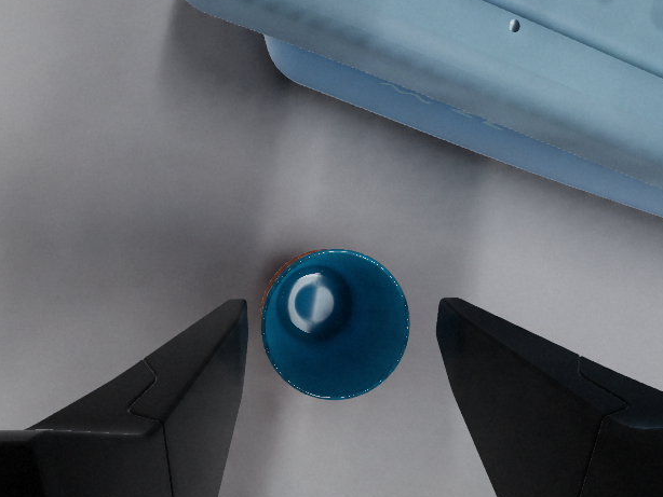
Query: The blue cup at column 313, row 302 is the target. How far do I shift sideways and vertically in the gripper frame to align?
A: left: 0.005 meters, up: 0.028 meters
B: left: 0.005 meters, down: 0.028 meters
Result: B
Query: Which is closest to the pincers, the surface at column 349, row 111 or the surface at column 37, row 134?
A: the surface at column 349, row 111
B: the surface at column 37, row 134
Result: A
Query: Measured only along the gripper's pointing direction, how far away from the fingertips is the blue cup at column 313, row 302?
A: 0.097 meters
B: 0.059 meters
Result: B
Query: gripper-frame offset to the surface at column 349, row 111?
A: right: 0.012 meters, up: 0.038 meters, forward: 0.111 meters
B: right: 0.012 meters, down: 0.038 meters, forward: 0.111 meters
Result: A
